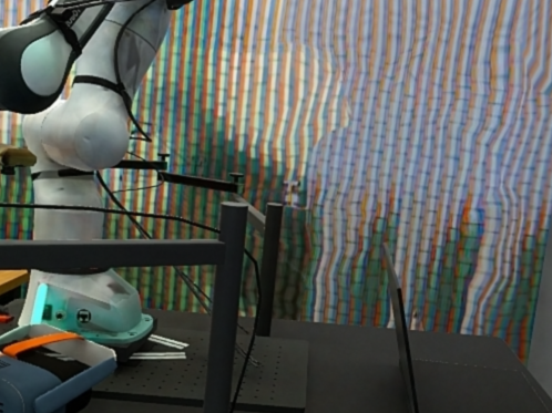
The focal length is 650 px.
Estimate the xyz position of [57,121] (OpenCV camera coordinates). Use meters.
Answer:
(-0.345, -0.136, 1.072)

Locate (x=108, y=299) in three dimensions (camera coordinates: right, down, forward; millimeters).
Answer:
(-279, 156, 1126)

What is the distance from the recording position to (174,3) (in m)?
1.11

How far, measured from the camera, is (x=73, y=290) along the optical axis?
3.671 feet

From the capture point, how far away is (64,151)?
105.8 cm

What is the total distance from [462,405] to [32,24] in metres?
0.85

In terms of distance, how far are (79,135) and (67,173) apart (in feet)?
0.48

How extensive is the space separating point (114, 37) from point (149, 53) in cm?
6.4

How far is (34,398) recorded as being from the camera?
2.830 feet

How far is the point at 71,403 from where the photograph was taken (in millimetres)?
912

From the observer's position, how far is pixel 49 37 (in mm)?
803

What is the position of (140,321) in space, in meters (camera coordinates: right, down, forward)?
(-0.239, 0.205, 1.193)

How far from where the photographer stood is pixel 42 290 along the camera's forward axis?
43.73 inches

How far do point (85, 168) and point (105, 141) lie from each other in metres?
0.07

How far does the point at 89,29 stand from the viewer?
0.86 metres

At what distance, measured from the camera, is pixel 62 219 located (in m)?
1.11
